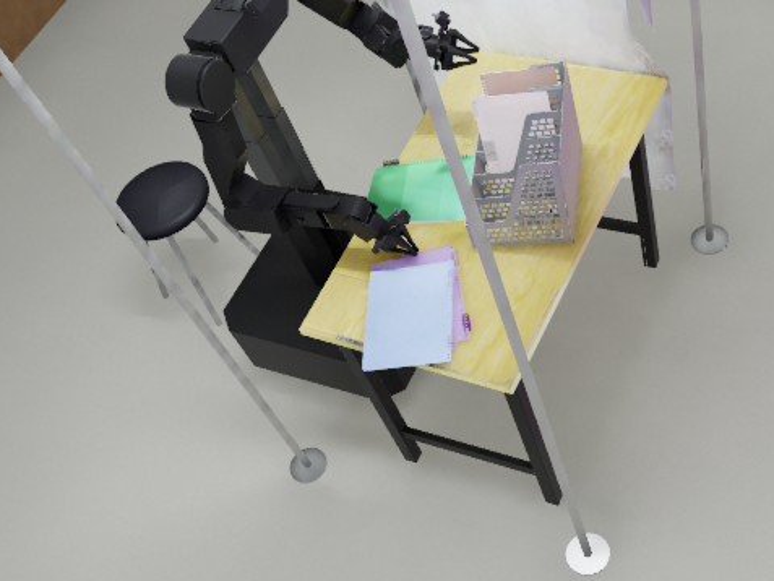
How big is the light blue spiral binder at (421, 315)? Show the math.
True size ≈ 21.4 cm
Opposite edges: (366, 314), (452, 316)
Size in pixels = sqrt((452 - 366)^2 + (316 - 314)^2) = 86 px
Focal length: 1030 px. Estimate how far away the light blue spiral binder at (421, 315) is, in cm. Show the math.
Depth = focal length * true size / size in pixels = 1030 * 21.4 / 86 = 256.3 cm
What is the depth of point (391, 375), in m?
3.120
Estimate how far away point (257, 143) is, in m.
2.704
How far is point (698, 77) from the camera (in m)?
2.743
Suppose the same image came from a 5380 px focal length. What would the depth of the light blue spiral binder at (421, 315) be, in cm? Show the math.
Depth = focal length * true size / size in pixels = 5380 * 21.4 / 86 = 1338.7 cm
